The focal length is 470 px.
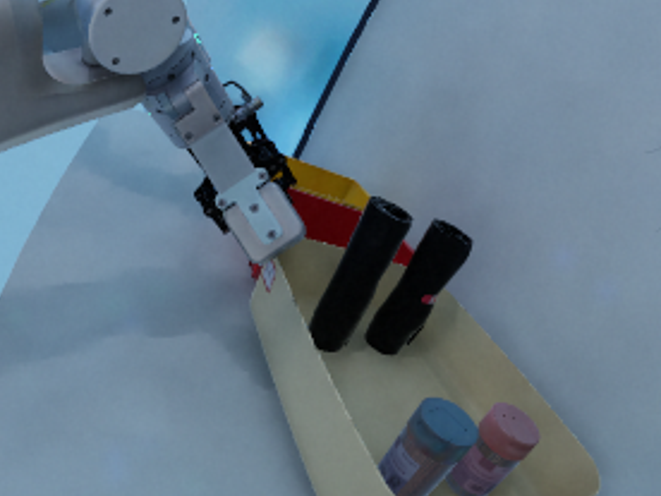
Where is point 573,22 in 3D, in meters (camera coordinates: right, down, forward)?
(0.323, -0.323, 0.534)

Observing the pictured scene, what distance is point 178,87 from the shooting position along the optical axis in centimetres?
28.0

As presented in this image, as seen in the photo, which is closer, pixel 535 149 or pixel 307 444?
pixel 307 444

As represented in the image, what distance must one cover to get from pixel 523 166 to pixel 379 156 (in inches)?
14.86

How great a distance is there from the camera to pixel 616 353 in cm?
38.9

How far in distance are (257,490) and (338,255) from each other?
0.29 m

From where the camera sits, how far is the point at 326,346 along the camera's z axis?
46.5cm

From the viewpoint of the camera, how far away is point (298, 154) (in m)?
1.29

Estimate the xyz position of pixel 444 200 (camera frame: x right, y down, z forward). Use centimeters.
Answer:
(17.2, -7.5, 69.5)

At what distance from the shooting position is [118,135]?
2.574 feet

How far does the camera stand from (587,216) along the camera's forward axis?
461mm

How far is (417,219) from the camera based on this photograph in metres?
0.74

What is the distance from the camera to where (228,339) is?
1.405ft

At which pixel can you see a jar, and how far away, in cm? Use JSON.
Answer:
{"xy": [420, 482], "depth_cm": 30.1}

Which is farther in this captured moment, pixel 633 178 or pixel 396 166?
pixel 396 166

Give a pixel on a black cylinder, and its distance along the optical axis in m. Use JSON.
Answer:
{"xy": [355, 281], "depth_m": 0.438}

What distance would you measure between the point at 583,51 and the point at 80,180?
68.5 centimetres

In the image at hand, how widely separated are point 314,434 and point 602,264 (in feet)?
1.12

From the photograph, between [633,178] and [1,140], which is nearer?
[1,140]
